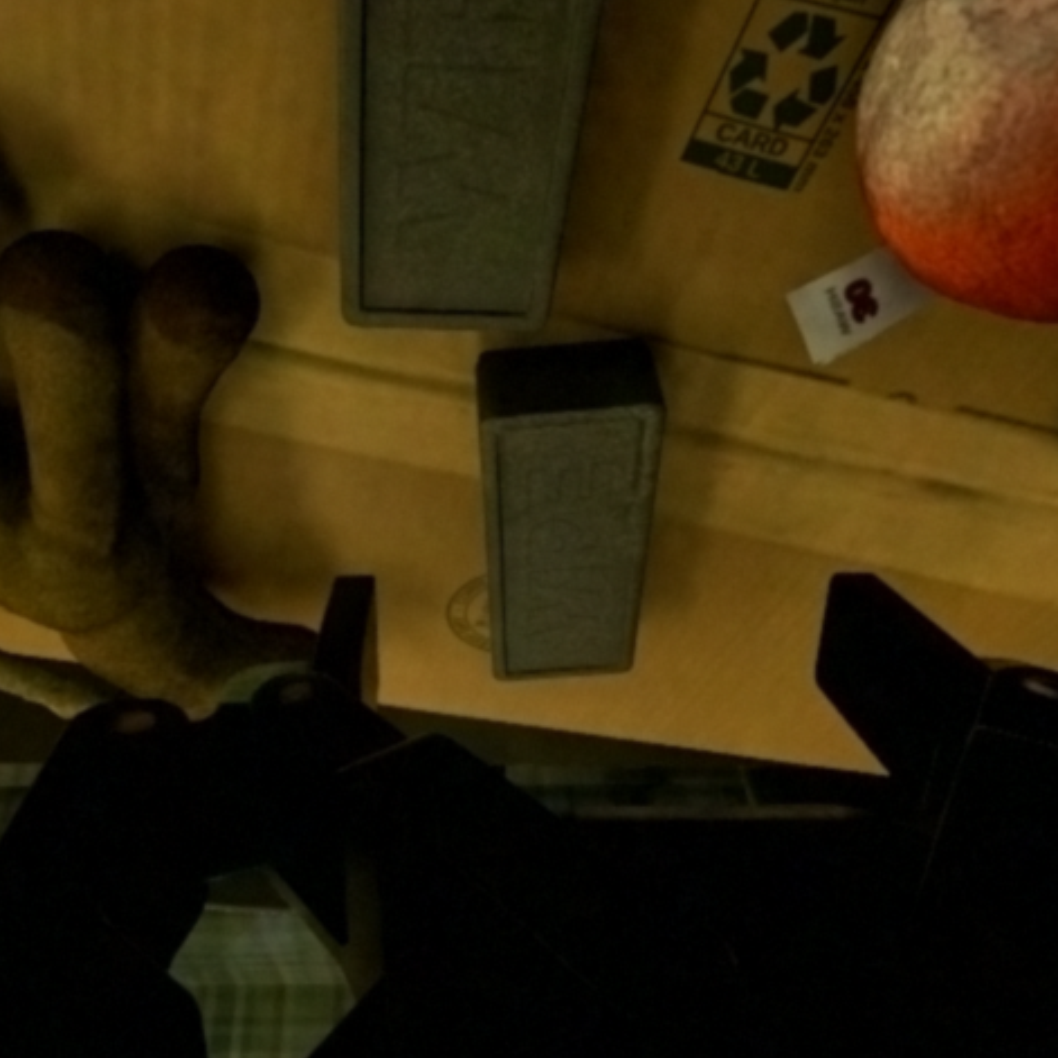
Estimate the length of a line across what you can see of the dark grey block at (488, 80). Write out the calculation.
Physical span ~ 4.9 cm
Edges: (339, 80), (590, 80)
Span in pixels = 590 - 339 = 251 px
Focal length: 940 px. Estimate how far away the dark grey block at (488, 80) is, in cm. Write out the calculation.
Distance = focal length * physical span / span in pixels = 940 * 4.9 / 251 = 18.4 cm
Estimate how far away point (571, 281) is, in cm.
24.8
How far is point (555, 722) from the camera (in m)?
0.416
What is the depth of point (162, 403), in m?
0.246
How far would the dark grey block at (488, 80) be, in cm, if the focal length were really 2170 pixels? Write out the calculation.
Distance = focal length * physical span / span in pixels = 2170 * 4.9 / 251 = 42.4 cm
